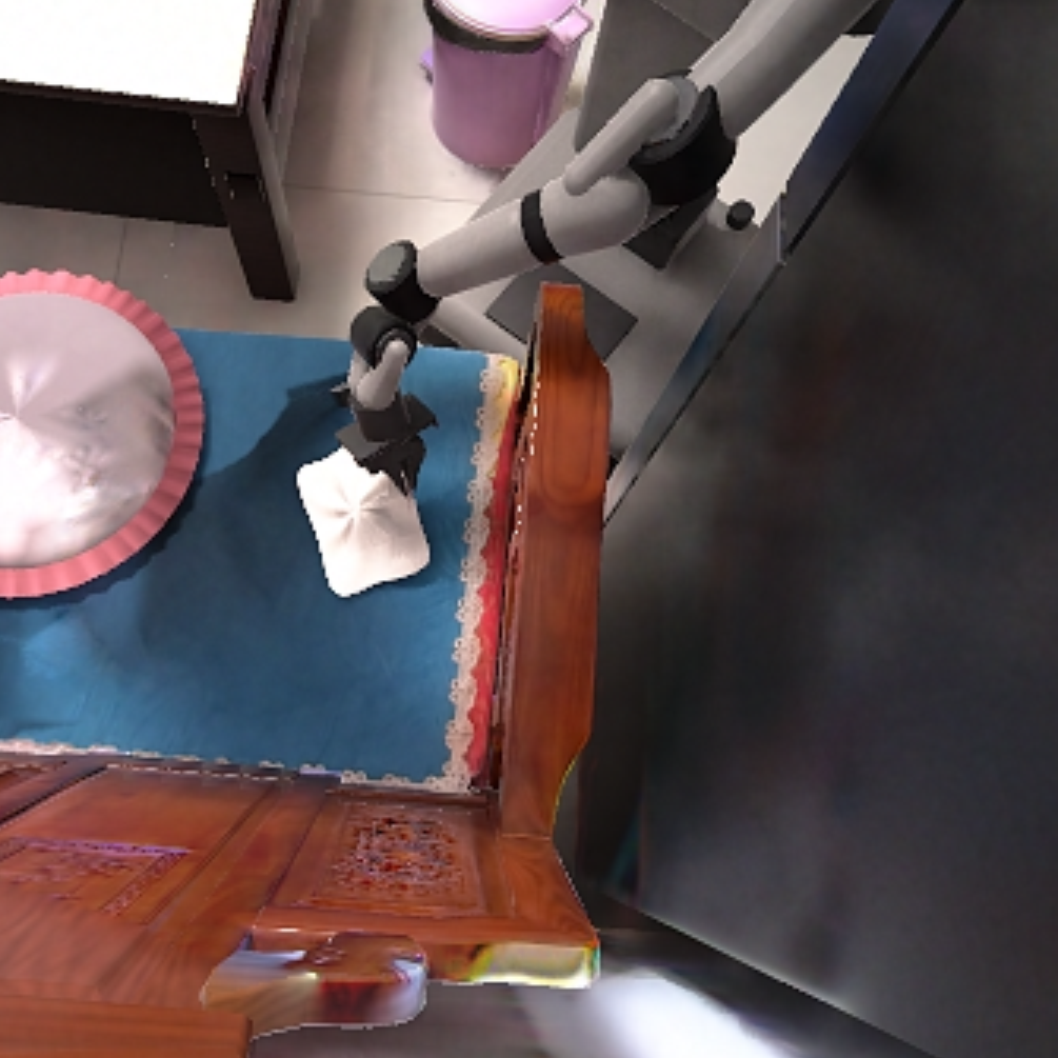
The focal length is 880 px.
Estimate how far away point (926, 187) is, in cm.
50.5
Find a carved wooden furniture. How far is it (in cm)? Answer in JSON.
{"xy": [219, 904], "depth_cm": 57.7}
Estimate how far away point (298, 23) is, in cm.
144.2
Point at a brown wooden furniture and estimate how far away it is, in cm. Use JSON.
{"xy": [560, 522], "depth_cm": 86.4}
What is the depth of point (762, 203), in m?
1.695
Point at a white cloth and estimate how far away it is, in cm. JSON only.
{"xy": [371, 516], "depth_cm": 106.5}
